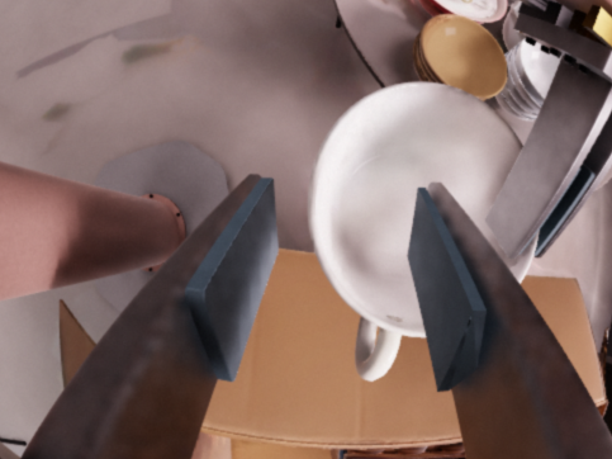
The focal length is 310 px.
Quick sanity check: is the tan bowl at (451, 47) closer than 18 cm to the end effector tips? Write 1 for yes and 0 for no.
0
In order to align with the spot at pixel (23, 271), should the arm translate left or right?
With respect to the fingers, the spot at pixel (23, 271) is located on the left.
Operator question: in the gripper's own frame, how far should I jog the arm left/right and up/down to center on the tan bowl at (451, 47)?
In the gripper's own frame, pointing the fingers straight at the tan bowl at (451, 47) calls for a shift of 14.3 cm to the right and 7.4 cm up.
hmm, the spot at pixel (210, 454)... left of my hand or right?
The lateral correction needed for the spot at pixel (210, 454) is to the left.
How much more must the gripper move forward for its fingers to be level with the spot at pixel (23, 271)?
Looking down the gripper's axis, the fingertips are behind the spot at pixel (23, 271) by 8.6 cm.
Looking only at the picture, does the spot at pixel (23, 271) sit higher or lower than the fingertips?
The spot at pixel (23, 271) is lower in the picture.
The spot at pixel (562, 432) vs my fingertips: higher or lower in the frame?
The spot at pixel (562, 432) is lower in the frame.
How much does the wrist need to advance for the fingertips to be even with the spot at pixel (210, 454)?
The spot at pixel (210, 454) lies ahead of the gripper tips, along the gripper axis, by 3.1 cm.
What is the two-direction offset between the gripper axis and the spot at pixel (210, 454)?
To center the spot at pixel (210, 454) on the tool axis, the gripper moves 14.4 cm to the left and 31.1 cm down.
